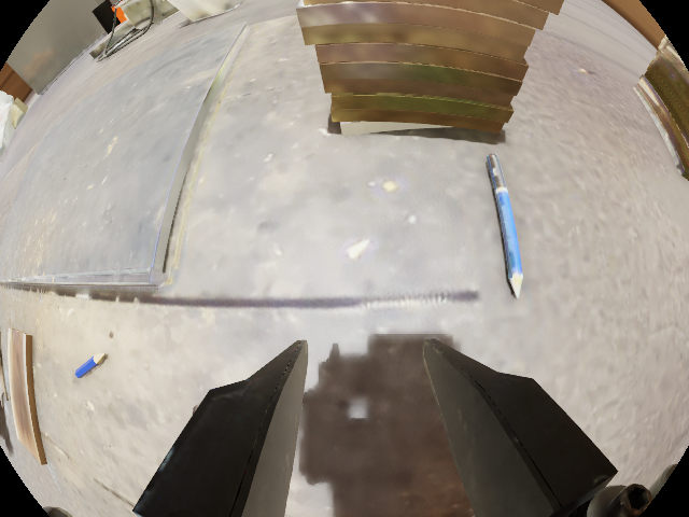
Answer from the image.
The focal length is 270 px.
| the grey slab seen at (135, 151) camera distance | 17.8 cm |
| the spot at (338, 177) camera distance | 16.0 cm |
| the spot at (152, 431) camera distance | 12.2 cm |
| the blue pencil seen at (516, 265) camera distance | 12.5 cm |
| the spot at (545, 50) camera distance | 19.9 cm |
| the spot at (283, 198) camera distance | 15.9 cm |
